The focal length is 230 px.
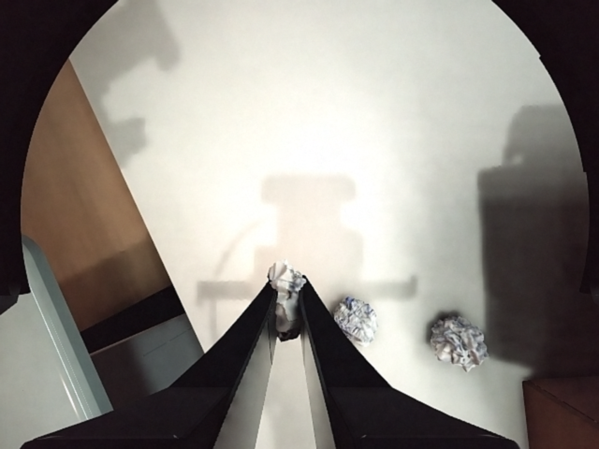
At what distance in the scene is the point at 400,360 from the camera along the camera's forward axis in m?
0.19

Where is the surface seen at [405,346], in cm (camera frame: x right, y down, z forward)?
(9.0, 10.4, 19.3)

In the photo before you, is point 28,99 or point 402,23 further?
point 402,23

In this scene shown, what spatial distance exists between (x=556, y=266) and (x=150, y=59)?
407 mm

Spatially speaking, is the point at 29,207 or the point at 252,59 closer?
the point at 252,59

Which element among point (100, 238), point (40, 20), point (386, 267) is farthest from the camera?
point (100, 238)

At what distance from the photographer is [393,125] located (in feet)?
0.67

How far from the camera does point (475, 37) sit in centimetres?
21.0

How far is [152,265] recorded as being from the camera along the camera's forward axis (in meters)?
0.94

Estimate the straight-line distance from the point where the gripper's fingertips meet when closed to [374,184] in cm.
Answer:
13.1

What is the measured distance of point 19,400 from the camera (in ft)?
0.63

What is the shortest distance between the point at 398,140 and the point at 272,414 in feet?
0.85

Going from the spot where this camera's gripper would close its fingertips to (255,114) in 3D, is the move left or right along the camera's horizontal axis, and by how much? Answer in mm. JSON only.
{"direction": "left", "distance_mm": 35}

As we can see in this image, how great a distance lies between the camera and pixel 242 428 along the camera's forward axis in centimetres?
6.2

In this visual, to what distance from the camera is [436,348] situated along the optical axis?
0.18 m

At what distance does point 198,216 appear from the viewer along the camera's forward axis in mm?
200

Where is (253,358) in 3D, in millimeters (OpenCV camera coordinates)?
(-14, 40, 67)

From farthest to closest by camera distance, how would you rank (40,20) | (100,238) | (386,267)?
(100,238)
(386,267)
(40,20)

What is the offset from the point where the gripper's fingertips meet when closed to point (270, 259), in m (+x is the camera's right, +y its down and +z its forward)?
(-0.020, 0.000, 0.084)

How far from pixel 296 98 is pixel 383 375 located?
0.25 m

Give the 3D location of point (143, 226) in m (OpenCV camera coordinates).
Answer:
(-0.650, 0.010, 0.948)

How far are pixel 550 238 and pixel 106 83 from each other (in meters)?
0.42

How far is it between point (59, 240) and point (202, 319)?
1.18 m

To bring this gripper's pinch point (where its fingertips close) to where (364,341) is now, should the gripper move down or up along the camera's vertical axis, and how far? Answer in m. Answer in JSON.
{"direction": "down", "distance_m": 0.058}

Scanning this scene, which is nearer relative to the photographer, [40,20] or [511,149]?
[40,20]

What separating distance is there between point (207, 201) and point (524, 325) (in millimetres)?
294

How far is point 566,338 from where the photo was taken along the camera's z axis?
0.633 feet
